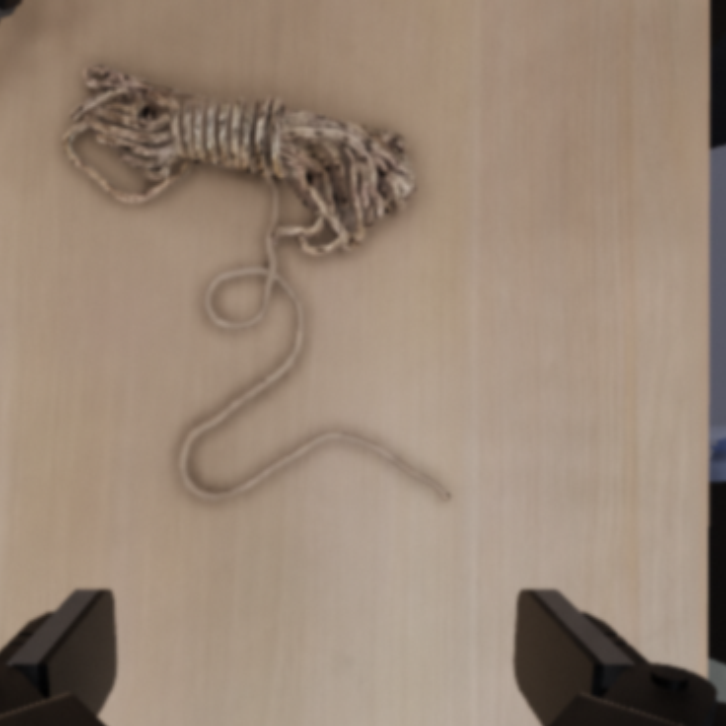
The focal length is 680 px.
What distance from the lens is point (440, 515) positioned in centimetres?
40.2

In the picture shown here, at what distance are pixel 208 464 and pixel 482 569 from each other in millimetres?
176

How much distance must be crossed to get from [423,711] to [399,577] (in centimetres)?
8.0

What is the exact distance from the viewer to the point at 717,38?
0.631m

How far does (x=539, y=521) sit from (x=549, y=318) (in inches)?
4.87

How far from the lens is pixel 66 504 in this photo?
38.2 cm

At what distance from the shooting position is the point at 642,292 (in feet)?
1.446

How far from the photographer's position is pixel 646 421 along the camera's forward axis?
0.425 metres

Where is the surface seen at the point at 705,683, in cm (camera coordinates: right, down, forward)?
(4.9, 4.7, 9.7)

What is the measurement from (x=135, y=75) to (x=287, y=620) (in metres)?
0.346

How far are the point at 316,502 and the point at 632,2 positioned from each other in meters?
0.368

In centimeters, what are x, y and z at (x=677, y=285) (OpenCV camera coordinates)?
(19.0, -4.3, 44.4)

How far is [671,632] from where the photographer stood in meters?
0.401

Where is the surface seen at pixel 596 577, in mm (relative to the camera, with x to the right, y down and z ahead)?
(139, 130, 403)

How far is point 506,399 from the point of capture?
420mm

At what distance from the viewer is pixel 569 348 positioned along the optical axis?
430 mm

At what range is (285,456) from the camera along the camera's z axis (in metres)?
0.395
